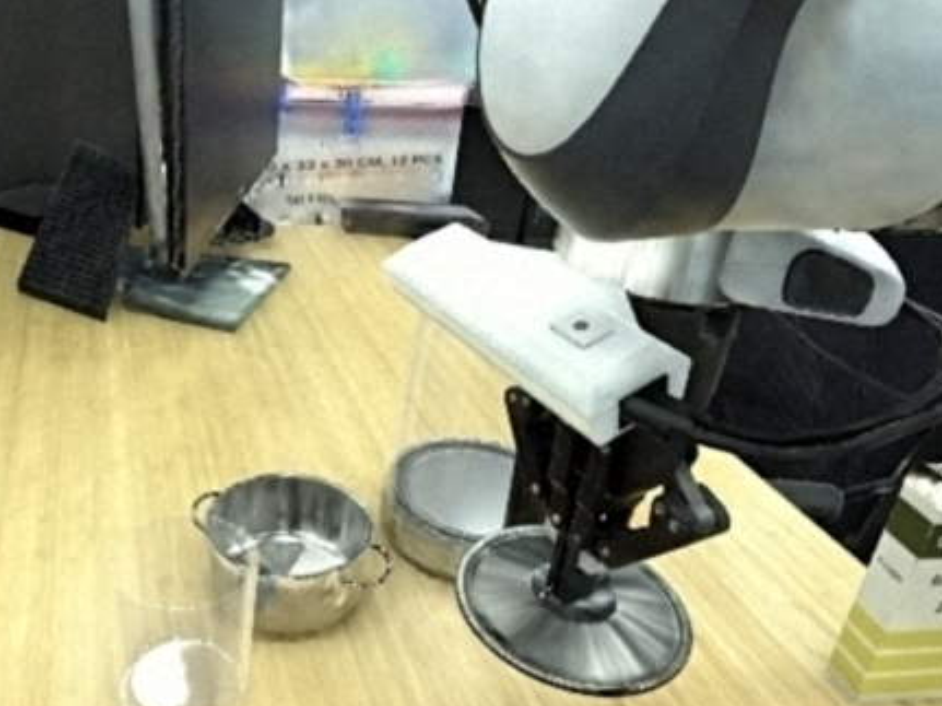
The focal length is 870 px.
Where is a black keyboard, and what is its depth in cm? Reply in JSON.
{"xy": [81, 221], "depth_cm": 114.6}
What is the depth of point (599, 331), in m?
0.290
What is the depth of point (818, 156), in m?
0.201
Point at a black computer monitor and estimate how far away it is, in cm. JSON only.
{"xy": [189, 116], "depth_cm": 81.6}
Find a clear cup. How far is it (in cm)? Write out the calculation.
Location: (162, 626)
Edge pixels: (112, 626), (251, 626)
Size in pixels = 251 - 112 = 139 px
Actual size ≈ 7.8 cm
Distance from the camera = focal length * actual size / size in pixels = 870 * 7.8 / 139 = 48.8 cm
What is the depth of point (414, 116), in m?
1.516
